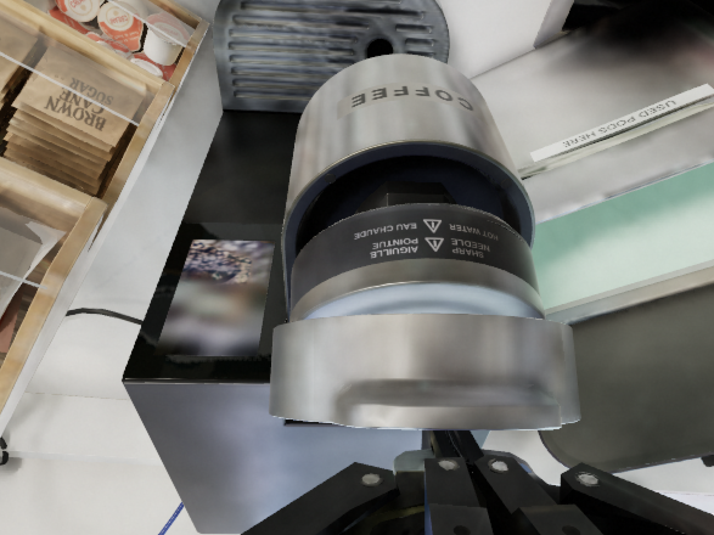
Give the depth of pixel column 39, row 516 relative to the camera. Use cm. No need to be exact.
73

Give the depth of pixel column 139, row 452 relative to the camera. Use cm. No need to be exact.
80

Give the depth of pixel column 263, row 253 relative to the camera. Use cm. No need to be exact.
32

